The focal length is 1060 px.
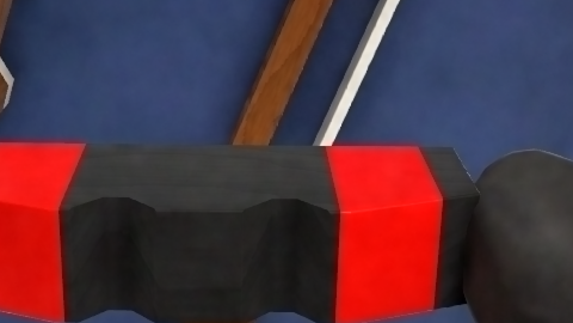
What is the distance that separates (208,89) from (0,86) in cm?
5.4

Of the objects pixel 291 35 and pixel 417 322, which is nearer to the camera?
pixel 291 35

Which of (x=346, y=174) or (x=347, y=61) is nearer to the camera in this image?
(x=346, y=174)

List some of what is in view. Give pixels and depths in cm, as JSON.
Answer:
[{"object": "bridge", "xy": [85, 211], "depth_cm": 9.8}, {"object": "bow", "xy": [269, 83], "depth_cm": 26.8}]

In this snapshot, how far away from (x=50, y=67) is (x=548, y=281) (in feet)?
0.673

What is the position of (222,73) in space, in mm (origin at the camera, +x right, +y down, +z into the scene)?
(-17, -23, 278)

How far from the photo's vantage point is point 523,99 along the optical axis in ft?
0.926

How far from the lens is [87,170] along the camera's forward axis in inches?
4.19

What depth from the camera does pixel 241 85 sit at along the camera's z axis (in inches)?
11.00

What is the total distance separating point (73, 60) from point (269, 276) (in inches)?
7.30

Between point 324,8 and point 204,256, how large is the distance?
171 mm

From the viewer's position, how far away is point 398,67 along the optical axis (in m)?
0.279

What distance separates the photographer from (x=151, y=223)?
9.8 cm

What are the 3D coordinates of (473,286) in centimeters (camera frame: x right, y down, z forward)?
(1.8, 1.2, 10.3)

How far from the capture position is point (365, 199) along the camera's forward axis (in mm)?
101

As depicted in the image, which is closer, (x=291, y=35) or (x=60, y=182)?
(x=60, y=182)

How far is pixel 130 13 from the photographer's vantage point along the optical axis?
272mm

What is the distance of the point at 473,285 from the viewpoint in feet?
0.338
